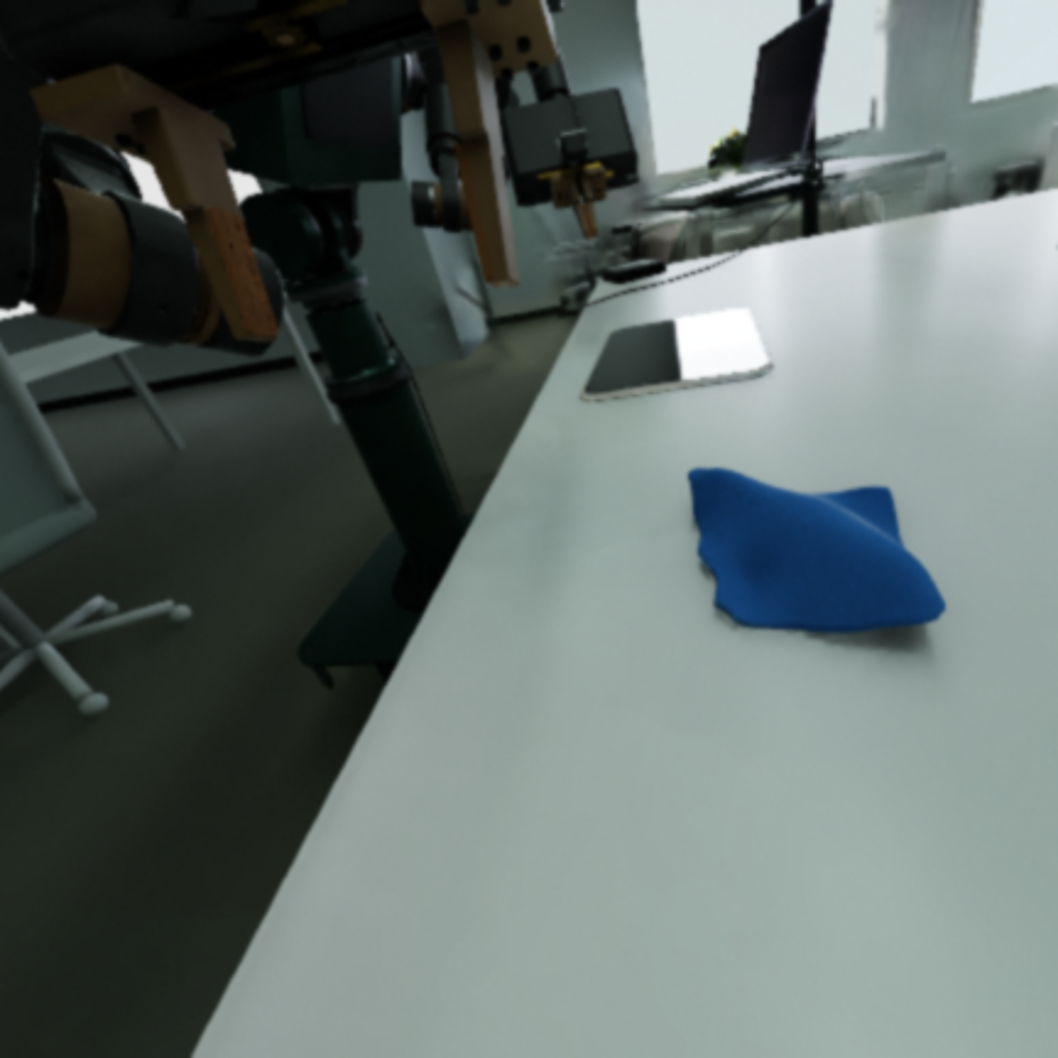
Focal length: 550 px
greater camera distance (the computer screen located at (782, 131), the blue cleaning cloth located at (838, 581)): computer screen
the blue cleaning cloth located at (838, 581) max extent (inches): 3.6
